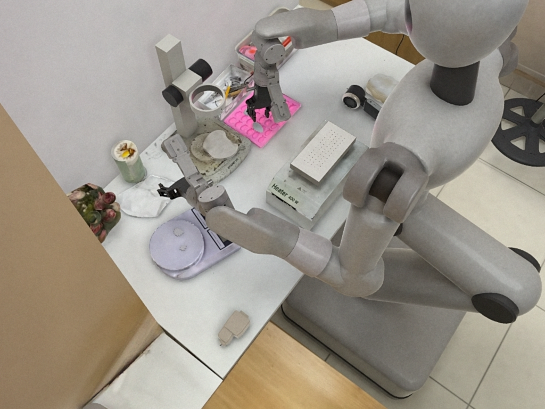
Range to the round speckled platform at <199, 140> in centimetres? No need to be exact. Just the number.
146
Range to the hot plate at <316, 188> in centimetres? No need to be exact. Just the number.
130
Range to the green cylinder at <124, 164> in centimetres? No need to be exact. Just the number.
132
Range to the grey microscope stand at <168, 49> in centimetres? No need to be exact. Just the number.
117
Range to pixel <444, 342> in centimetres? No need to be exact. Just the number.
171
